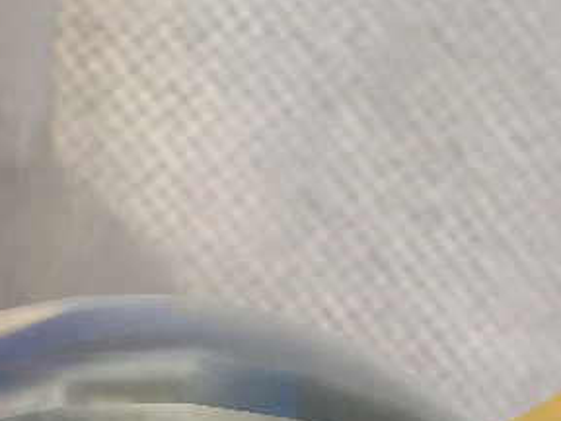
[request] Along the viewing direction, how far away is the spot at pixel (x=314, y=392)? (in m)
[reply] I'd estimate 0.09m.
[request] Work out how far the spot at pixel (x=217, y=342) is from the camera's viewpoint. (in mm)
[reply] That's 92mm.
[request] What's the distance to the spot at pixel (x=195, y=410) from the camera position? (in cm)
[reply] 8cm from the camera.
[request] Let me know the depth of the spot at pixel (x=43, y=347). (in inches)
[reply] Roughly 4in.
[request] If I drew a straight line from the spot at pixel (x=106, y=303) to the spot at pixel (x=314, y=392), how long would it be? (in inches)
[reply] ~1in
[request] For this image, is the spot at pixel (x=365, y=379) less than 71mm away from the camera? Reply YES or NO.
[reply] NO
